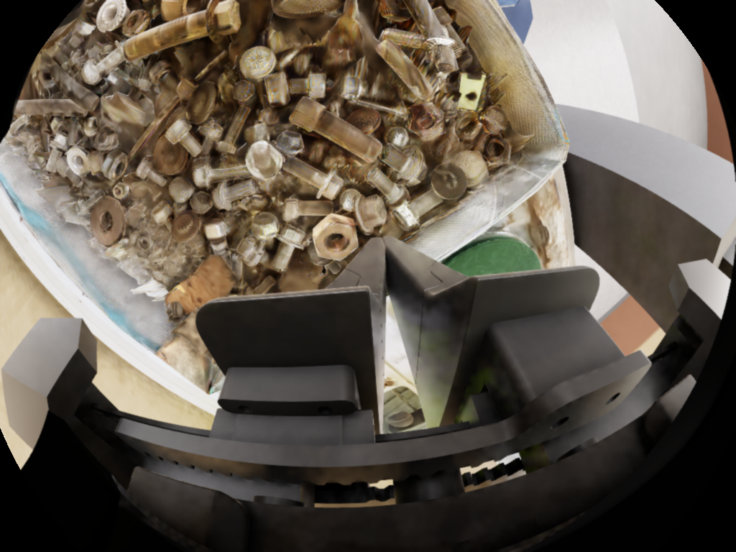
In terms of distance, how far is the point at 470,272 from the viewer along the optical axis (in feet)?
0.53

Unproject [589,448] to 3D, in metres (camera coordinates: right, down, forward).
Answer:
(0.020, 0.015, 0.015)

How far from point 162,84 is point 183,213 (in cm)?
6.8

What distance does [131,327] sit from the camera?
0.382 feet

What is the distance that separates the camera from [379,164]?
0.11m

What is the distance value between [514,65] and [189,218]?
0.16 metres

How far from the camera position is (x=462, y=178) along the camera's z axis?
0.12m

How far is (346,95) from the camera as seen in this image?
95 mm

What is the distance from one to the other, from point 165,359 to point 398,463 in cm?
16.0

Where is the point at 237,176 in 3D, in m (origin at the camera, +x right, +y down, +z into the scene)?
(-0.060, -0.046, 0.112)

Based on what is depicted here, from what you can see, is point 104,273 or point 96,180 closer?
point 96,180

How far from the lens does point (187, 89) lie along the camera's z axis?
3.24 inches

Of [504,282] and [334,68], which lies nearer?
[504,282]

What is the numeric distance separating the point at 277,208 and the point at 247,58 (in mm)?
74

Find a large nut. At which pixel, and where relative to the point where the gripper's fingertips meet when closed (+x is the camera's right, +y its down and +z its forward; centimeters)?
(347, 248), offset (-1.5, -0.2, 1.3)

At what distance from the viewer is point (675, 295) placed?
32 mm

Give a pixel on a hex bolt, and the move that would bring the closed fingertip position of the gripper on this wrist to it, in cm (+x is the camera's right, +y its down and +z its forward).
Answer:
(229, 16), offset (-5.5, -8.2, -5.4)

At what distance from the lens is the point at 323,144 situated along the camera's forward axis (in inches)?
4.22

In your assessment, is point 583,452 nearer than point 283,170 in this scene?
Yes
